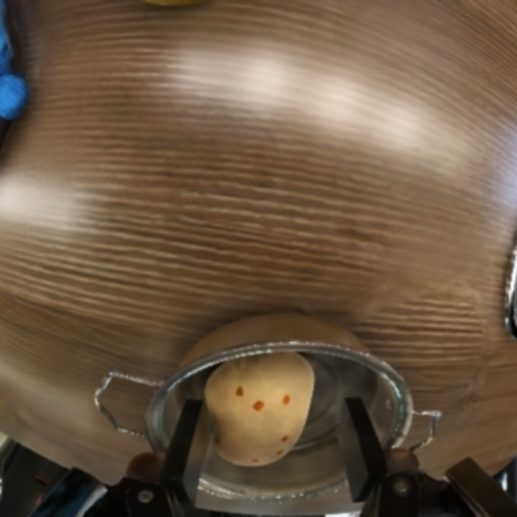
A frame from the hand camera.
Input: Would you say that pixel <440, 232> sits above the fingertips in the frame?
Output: Yes.
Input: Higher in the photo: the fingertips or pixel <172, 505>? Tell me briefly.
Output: In the photo, the fingertips appear higher than pixel <172, 505>.
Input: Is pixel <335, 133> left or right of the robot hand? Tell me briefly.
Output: Looks like right.
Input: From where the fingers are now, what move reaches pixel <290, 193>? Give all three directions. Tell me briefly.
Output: Roughly 4mm to the right, 79mm up and 14mm forward.
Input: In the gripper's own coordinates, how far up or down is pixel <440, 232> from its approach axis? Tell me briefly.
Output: Should be 67mm up.
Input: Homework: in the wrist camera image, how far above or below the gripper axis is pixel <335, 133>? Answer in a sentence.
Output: That's 99mm up, gripper frame.
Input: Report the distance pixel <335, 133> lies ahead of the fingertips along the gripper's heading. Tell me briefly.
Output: Roughly 14mm.
